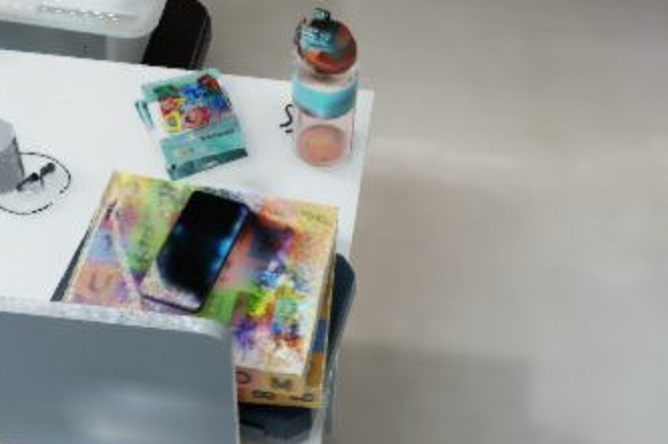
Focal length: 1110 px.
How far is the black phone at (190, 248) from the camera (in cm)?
146.2
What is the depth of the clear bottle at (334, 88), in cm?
162.4
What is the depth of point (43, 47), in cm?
225.5
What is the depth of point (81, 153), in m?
1.746
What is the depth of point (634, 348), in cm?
247.0
